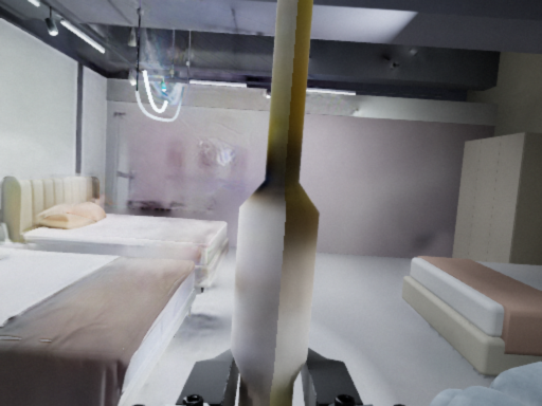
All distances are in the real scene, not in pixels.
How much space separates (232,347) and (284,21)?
11.0cm

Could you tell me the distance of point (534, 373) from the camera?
369 millimetres

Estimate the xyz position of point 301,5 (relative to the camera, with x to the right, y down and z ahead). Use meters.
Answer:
(0.010, -0.063, 0.117)

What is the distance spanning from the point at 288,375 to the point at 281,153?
0.073m

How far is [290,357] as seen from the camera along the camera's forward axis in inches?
4.73

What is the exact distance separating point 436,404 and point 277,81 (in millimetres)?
321

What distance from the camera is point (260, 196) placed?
0.396 ft

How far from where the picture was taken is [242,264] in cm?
12.1

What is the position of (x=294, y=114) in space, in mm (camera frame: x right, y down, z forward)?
(8, -29, 120)

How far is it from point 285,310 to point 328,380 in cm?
2.4

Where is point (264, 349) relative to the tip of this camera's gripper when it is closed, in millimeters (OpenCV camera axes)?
(-2, -16, -40)

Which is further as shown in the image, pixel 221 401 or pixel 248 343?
pixel 248 343

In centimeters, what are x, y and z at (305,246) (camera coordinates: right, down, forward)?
(1.1, 1.4, 11.8)

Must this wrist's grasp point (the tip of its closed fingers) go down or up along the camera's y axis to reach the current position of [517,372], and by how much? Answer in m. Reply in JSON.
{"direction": "down", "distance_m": 0.106}

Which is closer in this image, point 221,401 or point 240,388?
point 221,401

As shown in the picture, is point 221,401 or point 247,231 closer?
point 221,401

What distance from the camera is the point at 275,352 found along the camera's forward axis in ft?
0.387

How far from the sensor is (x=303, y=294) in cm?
12.0

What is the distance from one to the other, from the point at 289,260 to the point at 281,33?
2.87 inches

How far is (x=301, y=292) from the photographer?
0.119m

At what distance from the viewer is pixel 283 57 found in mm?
119

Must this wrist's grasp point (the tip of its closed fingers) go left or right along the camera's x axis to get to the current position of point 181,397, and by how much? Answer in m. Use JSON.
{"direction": "left", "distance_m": 0.024}

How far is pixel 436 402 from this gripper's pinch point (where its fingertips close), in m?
0.241

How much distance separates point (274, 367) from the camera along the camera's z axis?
119 millimetres
